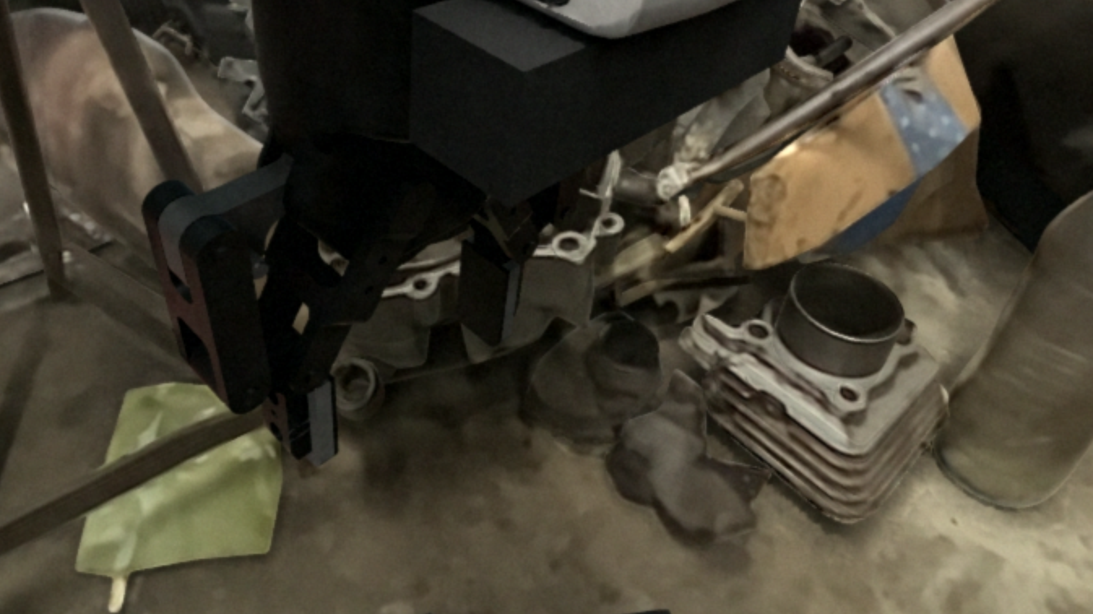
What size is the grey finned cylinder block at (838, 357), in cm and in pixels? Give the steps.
Actual span ≈ 14.2 cm
Edge pixels: (749, 453), (896, 296)
Span in pixels = √((896 - 749)² + (453 - 296)²) = 215 px
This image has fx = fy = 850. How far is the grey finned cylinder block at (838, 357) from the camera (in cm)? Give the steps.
Distance = focal length × actual span / span in pixels = 850 × 14.2 / 215 = 56.1 cm
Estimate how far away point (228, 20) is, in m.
0.57
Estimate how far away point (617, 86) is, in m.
0.15
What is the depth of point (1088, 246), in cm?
46.6
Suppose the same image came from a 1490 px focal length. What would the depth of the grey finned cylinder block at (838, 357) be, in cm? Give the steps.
Distance = focal length × actual span / span in pixels = 1490 × 14.2 / 215 = 98.4 cm
